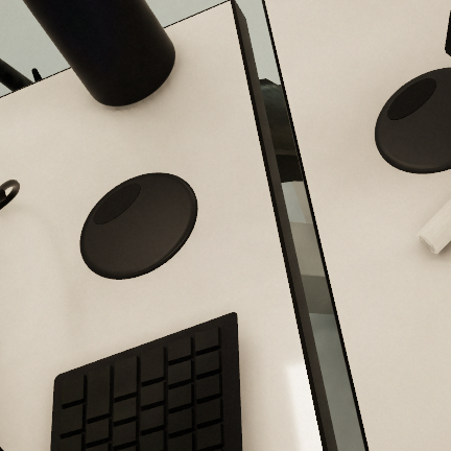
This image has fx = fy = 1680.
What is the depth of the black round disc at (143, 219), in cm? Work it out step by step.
Physical size ≈ 9.1 cm
Opposite edges: (92, 271), (184, 179)
Apparent size = √((184 - 92)² + (271 - 179)²) = 130 px
Depth = focal length × physical size / apparent size = 1680 × 9.1 / 130 = 117.6 cm
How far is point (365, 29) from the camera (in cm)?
121.0
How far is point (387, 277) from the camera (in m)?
1.07
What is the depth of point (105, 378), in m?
1.08
